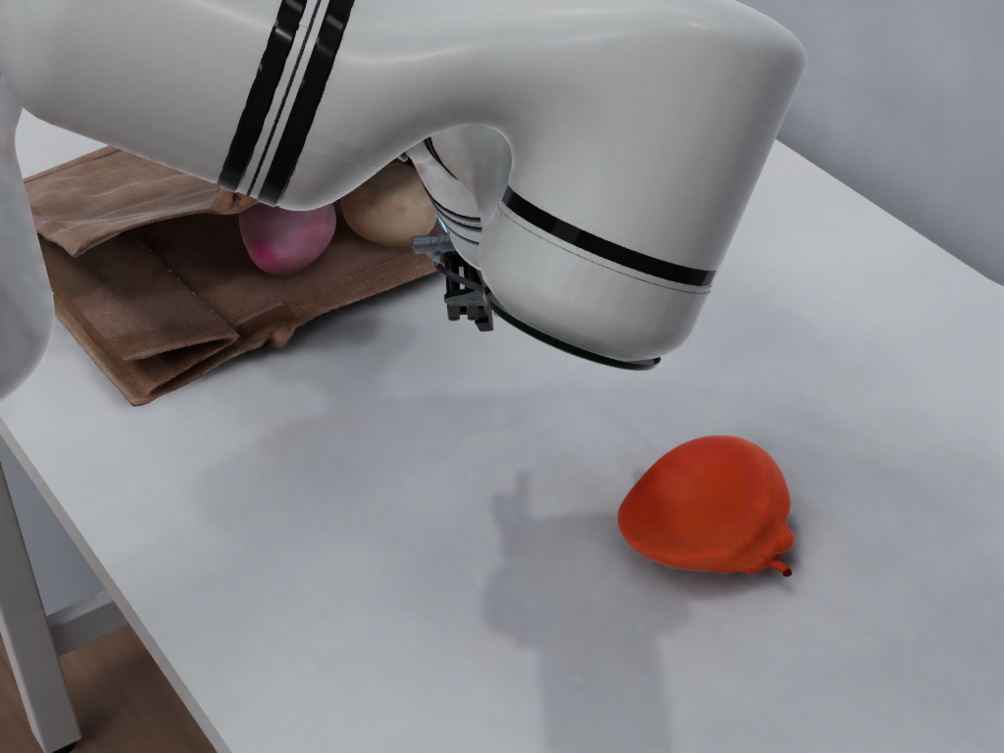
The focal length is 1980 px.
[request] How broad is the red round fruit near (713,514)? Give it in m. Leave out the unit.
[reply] 0.091
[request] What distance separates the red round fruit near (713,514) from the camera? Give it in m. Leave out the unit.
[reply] 1.044
